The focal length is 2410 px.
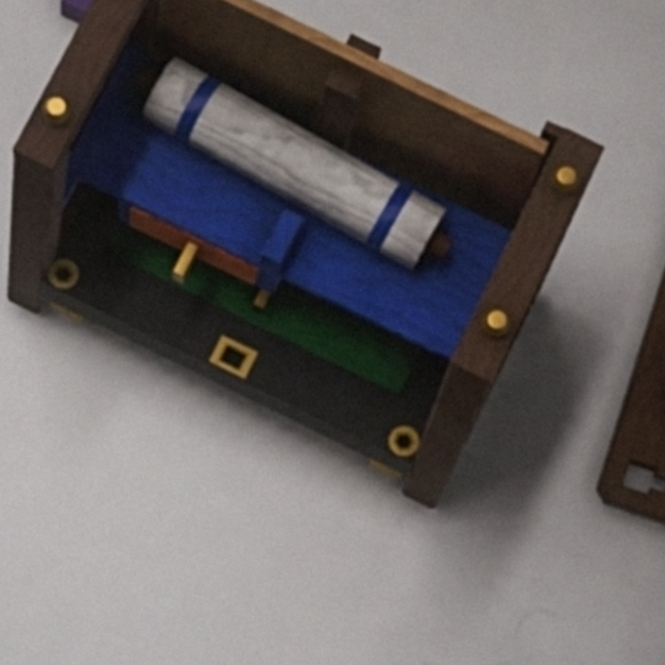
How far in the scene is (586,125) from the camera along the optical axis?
1.067m

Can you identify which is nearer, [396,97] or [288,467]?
[396,97]

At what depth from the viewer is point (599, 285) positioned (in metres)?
1.052

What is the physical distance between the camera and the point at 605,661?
1.018 metres

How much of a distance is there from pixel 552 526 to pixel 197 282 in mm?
189

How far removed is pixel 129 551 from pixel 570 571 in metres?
0.187

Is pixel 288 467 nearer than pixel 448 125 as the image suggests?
No

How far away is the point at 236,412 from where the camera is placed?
1.028 metres

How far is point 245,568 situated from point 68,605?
75mm

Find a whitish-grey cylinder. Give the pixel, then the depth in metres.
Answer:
[347,190], 0.886 metres

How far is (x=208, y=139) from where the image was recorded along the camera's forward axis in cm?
89.1

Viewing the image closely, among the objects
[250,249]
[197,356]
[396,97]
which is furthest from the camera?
[197,356]

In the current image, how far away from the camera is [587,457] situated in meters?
1.036

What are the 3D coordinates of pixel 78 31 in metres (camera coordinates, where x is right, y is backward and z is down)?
(-0.087, -0.825, -0.103)

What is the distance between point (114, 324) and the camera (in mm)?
975

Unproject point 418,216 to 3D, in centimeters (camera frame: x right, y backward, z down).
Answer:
(3.2, -88.6, -4.3)

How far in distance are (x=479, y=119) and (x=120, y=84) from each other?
0.155 metres

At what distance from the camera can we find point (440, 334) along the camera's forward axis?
0.902 m
